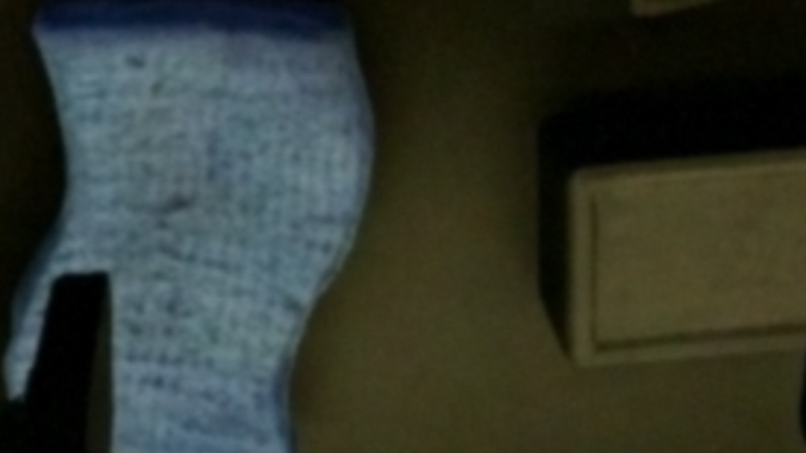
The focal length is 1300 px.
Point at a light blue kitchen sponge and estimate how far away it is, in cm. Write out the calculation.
Position in the image: (272, 166)
Opposite edges: (56, 223), (349, 249)
Span in pixels = sqrt((349 - 56)^2 + (249 - 223)^2) = 294 px
Real span ≈ 6.3 cm
Distance = focal length * real span / span in pixels = 1300 * 6.3 / 294 = 27.9 cm
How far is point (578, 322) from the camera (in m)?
0.280
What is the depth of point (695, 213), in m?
0.269
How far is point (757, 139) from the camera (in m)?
0.266
